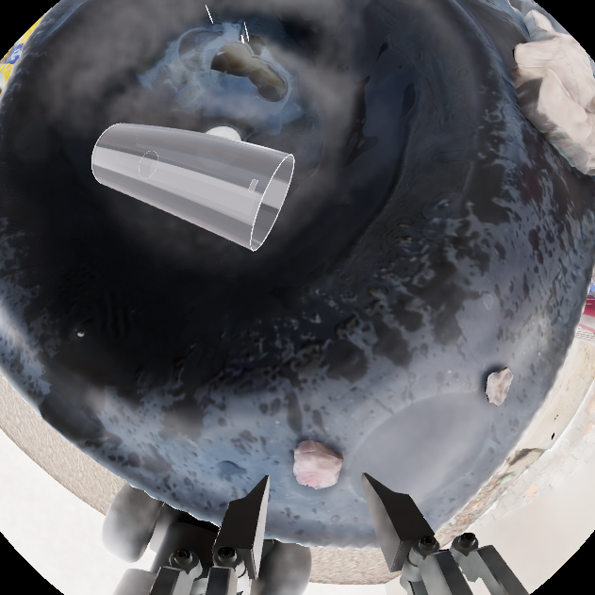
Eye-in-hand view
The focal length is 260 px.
Which is the closer of the two, the clear tapered cylinder located at (254, 175) or the small pink chunk located at (314, 464)? -> the small pink chunk
What's the 3D distance the beige crumpled rag located at (532, 117) to the small pink chunk located at (314, 464), in meters? No need to be exact. -> 0.24 metres
Say whether the spot at pixel (164, 51) is located less than 0.1 metres from the camera that shot this. Write 1 for yes and 0 for no. -> 0
Range to the beige crumpled rag located at (532, 117), in meters? No need to be exact. -> 0.09 metres
Depth-wise, how much farther is the spot at pixel (403, 144) than the spot at pixel (289, 539), in meters? No need to be exact. -> 0.05 metres
